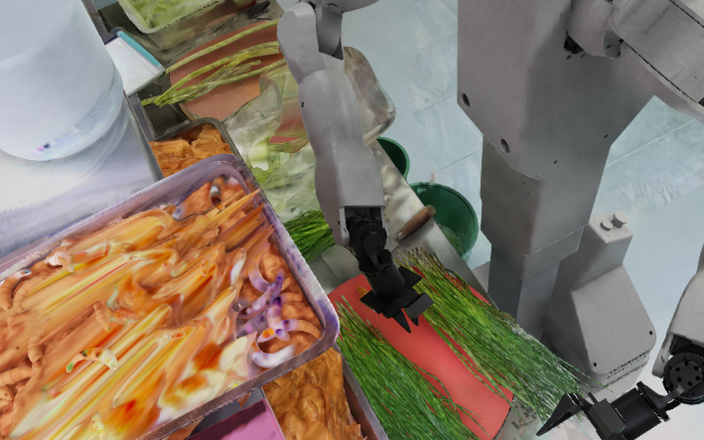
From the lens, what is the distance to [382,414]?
1.291 meters

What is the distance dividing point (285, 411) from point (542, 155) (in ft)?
1.922

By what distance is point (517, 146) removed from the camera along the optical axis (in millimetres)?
1157

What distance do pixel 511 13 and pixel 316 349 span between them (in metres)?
0.512

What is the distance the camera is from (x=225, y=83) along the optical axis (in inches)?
75.14

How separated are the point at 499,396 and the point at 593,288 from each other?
2.439 ft

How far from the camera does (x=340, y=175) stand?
1225 mm

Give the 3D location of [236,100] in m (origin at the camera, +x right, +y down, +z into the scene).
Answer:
(-0.301, -0.311, 1.896)

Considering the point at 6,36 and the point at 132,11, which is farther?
the point at 132,11

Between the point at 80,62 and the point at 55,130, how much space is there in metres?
0.112

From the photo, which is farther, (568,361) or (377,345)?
(568,361)

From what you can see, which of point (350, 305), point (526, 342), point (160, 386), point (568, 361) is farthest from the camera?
point (568, 361)

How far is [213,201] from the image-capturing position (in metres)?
1.027

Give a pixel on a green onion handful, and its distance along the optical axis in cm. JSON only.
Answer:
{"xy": [478, 322], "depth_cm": 136.2}

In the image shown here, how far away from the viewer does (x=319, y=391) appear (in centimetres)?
107.0

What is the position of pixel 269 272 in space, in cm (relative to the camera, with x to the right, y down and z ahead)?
(-10.8, 6.9, 95.1)

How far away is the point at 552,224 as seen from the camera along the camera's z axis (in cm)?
143.8

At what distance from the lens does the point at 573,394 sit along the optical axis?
106.4 centimetres
